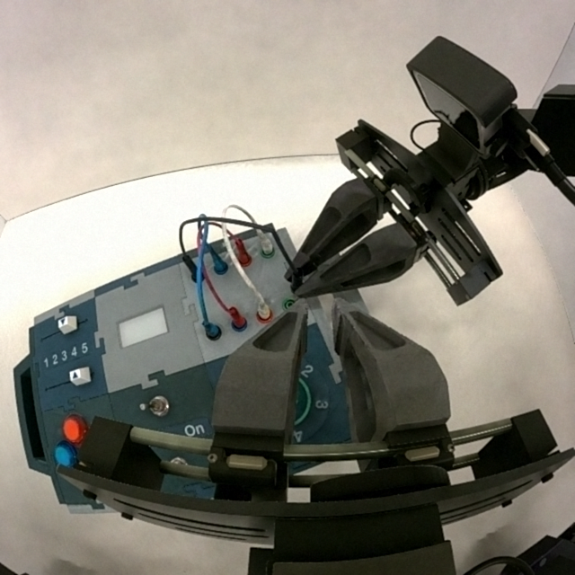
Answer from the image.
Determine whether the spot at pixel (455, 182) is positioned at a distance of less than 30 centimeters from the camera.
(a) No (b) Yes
(b) Yes
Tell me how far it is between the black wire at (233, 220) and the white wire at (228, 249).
1.9 centimeters.
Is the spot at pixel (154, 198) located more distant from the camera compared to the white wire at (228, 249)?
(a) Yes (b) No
(a) Yes
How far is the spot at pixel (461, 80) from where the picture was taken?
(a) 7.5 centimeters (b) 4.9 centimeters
(a) 7.5 centimeters
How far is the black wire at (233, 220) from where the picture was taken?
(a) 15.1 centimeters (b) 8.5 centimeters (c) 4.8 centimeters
(a) 15.1 centimeters
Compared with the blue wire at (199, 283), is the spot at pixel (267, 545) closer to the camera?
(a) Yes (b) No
(b) No
